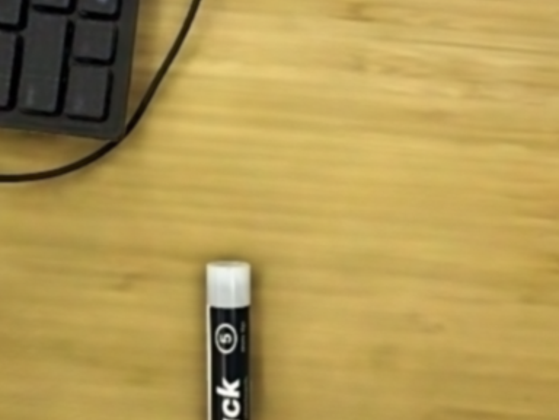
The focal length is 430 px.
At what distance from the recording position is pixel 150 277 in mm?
186

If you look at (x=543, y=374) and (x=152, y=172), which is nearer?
(x=152, y=172)

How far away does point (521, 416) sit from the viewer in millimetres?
211

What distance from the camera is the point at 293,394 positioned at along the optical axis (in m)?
0.20

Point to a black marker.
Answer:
[236, 409]

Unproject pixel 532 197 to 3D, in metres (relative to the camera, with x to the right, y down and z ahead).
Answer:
(0.111, -0.007, 0.212)

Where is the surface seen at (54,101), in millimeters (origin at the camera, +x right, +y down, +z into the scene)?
(-90, -43, 158)

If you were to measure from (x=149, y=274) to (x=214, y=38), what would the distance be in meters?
0.11

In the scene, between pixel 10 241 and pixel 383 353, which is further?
pixel 383 353

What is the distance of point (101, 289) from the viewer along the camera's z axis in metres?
0.18

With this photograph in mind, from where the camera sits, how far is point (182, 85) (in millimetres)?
187

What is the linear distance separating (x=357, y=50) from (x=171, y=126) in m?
0.09

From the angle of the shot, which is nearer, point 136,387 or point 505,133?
point 136,387

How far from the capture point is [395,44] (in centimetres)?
20.2

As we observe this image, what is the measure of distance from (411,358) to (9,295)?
17.8 centimetres

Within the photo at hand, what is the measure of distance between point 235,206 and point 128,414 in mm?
101

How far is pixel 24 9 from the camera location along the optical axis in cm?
15.6

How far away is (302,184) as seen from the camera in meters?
0.20
